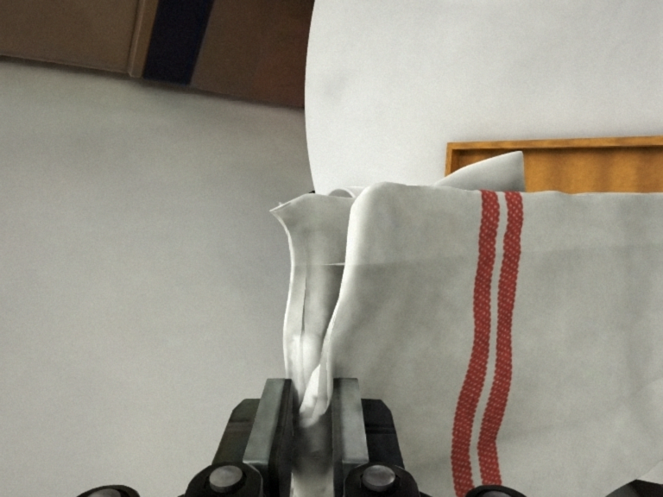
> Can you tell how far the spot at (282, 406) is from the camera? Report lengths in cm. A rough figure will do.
roughly 11 centimetres
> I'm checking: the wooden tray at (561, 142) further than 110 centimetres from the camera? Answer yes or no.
no
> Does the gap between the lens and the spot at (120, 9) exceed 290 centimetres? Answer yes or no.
no
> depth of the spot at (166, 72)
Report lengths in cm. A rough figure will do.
roughly 147 centimetres
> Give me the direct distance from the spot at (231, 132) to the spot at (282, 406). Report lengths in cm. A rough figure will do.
roughly 150 centimetres
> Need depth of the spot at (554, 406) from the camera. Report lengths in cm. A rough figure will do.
roughly 21 centimetres
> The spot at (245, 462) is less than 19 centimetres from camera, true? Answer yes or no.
yes
